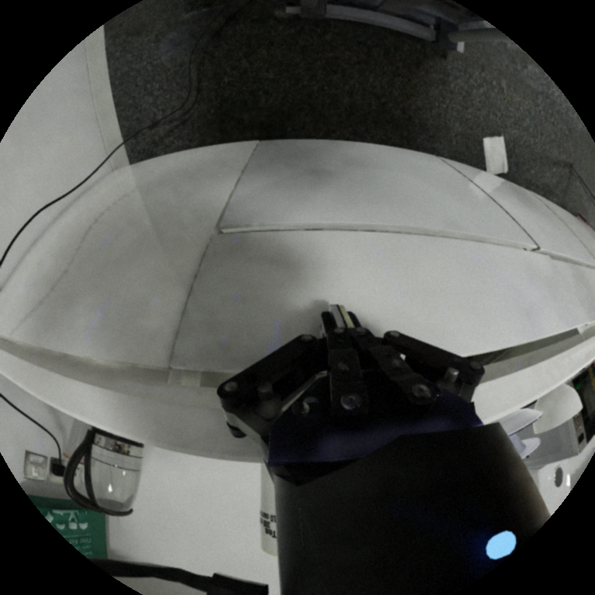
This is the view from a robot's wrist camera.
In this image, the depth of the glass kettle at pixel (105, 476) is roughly 274 mm.
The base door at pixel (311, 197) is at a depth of 319 mm.
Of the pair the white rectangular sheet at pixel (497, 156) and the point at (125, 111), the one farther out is the white rectangular sheet at pixel (497, 156).
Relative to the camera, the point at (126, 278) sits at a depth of 216 mm.
